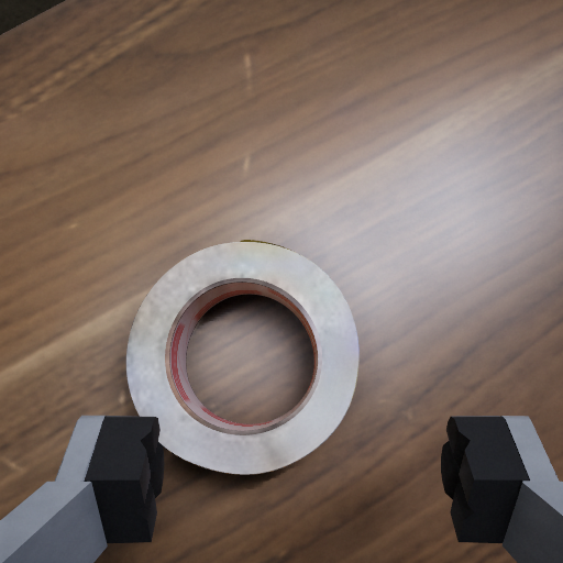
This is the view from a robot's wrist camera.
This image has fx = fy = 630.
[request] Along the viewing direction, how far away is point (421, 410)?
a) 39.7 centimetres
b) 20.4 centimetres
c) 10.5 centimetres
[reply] b)
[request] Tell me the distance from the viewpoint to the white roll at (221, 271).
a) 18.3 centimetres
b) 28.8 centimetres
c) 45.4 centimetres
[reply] a)
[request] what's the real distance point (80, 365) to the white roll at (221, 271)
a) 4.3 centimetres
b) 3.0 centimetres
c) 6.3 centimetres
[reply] c)
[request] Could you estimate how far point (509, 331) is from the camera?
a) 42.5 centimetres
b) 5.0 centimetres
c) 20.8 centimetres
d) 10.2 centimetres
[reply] c)
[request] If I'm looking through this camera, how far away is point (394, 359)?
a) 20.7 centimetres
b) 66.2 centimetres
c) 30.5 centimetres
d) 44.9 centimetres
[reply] a)
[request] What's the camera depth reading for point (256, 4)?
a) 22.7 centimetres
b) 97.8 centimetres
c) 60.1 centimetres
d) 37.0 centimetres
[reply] a)
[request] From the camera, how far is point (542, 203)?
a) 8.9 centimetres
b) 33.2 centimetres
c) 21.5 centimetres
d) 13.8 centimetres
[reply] c)
